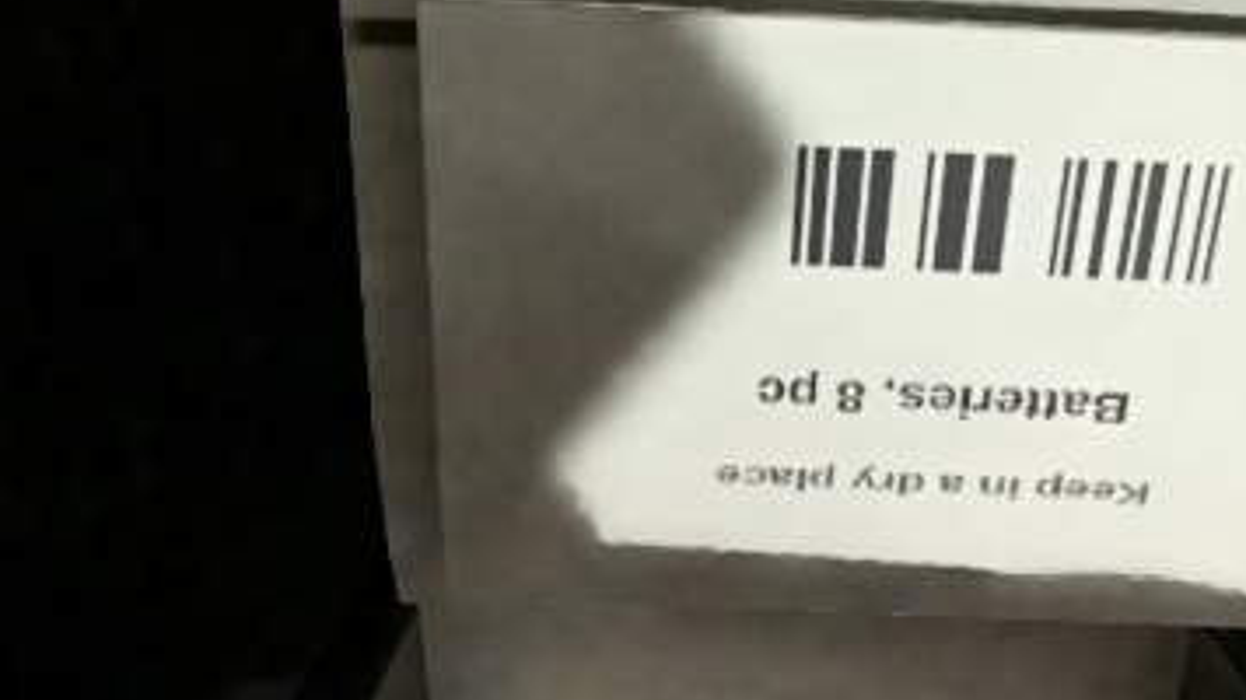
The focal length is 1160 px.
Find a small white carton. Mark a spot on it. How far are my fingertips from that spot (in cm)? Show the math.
Where the fingertips would meet: pixel (797, 606), depth ≈ 14.0 cm
Small white carton: pixel (652, 379), depth ≈ 9.3 cm
Forward = object depth − fingertip depth = 9.3 − 14.0 = -4.7 cm
Right of the fingertips ≈ -1.4 cm
Down from the fingertips ≈ -2.4 cm
Straight-line distance = √(forward² + right² + down²) = √((-4.7)² + (-1.4)² + (-2.4)²) = 5.5 cm
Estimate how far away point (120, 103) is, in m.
0.139
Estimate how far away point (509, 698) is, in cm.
12.3
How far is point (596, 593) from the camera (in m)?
0.100
